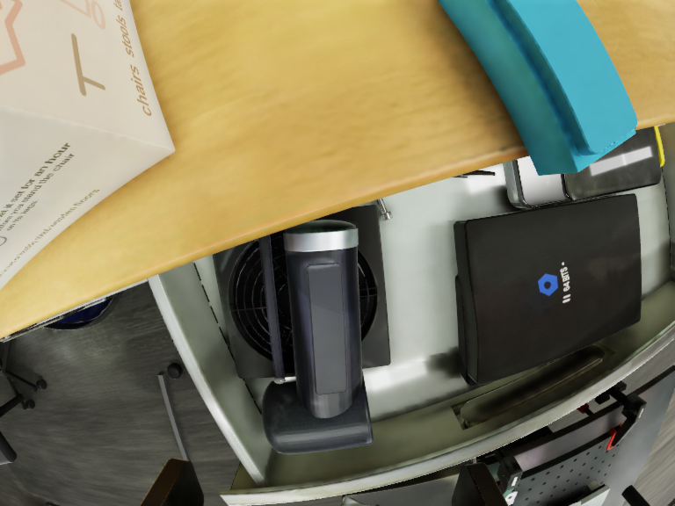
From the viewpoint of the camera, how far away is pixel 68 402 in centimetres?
119.5

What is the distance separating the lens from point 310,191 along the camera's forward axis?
0.08 m

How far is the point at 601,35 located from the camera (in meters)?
0.07

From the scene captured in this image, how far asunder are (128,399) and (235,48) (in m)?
1.62

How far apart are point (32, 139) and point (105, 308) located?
130.9 cm

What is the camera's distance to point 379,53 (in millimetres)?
78

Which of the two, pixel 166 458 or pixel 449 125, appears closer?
pixel 449 125

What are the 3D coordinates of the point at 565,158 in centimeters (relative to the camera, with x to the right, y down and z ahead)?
(5.9, -2.4, 6.6)

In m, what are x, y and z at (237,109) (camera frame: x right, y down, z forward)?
(-0.028, -0.040, 0.080)

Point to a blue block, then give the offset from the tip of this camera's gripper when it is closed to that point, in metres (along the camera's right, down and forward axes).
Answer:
(557,59), offset (0.057, -0.115, -0.030)

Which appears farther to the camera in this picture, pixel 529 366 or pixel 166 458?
pixel 166 458

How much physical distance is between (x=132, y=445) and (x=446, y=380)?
5.767 feet

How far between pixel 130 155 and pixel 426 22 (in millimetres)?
90

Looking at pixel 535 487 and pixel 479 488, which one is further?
pixel 535 487

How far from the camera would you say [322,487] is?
19.4 cm

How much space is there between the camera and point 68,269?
0.289ft

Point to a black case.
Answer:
(591,253)

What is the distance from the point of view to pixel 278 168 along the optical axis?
0.08 metres

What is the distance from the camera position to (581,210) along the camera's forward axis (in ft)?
0.67
